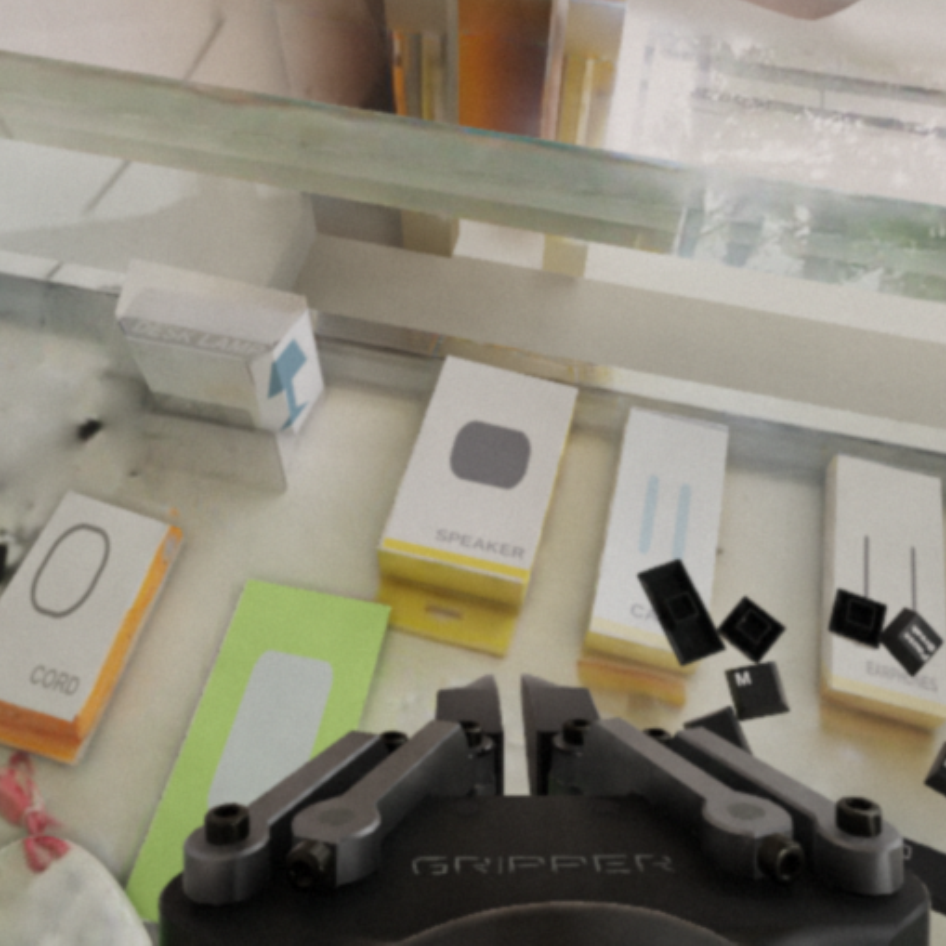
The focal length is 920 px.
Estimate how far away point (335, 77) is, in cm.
143.4
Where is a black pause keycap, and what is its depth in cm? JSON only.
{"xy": [906, 629], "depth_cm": 32.6}
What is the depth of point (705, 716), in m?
0.311
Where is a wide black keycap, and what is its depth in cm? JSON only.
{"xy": [681, 601], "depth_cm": 33.6}
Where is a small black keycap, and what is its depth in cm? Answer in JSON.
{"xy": [846, 625], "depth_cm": 33.0}
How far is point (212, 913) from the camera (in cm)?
10.6
